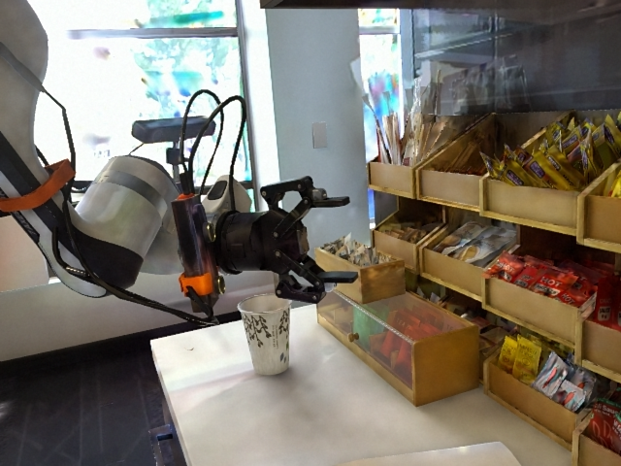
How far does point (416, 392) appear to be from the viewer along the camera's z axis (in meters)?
0.731

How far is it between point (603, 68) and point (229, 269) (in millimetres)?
575

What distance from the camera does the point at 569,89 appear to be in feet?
2.574

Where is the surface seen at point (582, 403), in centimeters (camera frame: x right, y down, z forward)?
(31.7, 19.8, 61.9)

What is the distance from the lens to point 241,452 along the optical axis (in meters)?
0.667

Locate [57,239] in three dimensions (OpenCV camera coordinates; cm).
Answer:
(-25.5, 0.6, 53.6)

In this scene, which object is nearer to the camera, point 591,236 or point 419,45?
point 591,236

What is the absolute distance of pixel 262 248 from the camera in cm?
64.8

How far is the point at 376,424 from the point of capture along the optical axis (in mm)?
704

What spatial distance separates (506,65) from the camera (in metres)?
0.889

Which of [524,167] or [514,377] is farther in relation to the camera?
[514,377]

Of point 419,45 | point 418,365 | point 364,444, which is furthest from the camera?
point 419,45

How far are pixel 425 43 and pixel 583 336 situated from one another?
2.393 feet

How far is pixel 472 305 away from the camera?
0.931 metres

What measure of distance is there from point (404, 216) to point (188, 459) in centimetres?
59.3

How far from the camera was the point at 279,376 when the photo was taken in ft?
2.807

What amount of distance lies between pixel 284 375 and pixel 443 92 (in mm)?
623
